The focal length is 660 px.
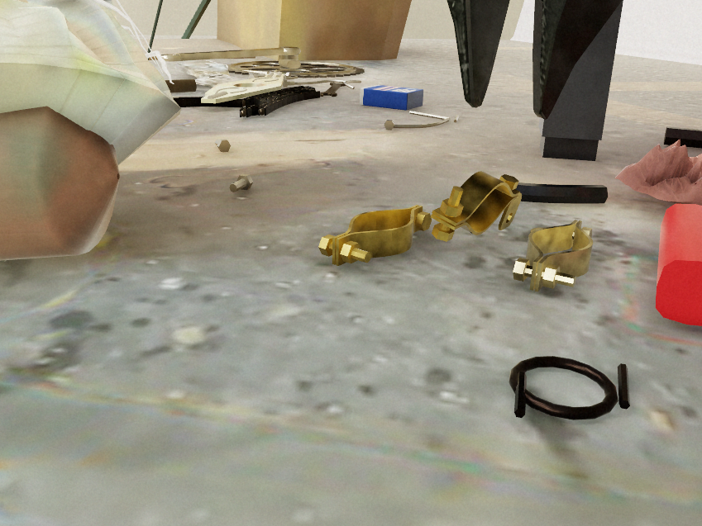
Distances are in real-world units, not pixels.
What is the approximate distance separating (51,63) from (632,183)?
303mm

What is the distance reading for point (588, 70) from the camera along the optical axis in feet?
1.50

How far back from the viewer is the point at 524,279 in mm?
264

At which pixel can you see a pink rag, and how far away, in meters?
[667,182], 0.354 meters

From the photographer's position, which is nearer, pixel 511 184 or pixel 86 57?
pixel 86 57

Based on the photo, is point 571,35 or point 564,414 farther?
point 571,35

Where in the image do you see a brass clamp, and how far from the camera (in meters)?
(465, 212), 0.281 meters

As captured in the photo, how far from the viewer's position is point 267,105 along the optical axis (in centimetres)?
63.1

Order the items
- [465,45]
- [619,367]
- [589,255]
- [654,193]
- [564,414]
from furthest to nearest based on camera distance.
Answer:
[654,193], [465,45], [589,255], [619,367], [564,414]

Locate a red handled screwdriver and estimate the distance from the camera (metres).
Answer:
[680, 296], 0.230 metres

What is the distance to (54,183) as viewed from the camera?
218mm

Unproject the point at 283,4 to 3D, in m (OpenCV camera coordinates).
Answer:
(-0.105, -0.403, 1.024)

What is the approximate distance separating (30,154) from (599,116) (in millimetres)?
386

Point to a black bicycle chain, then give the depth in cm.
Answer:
(262, 102), 64.3 cm

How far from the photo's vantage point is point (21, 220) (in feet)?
0.72

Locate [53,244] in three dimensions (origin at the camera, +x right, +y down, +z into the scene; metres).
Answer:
(-0.102, -0.006, 0.228)

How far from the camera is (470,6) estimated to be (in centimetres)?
30.0

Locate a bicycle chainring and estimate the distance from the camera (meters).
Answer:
[310,70], 0.979 meters

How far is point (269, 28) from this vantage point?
44.50 inches

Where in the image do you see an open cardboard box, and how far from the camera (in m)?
[328,18], 1.072 m

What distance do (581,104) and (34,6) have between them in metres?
0.37

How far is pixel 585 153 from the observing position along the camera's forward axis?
18.94 inches

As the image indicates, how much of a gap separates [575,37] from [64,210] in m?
0.23
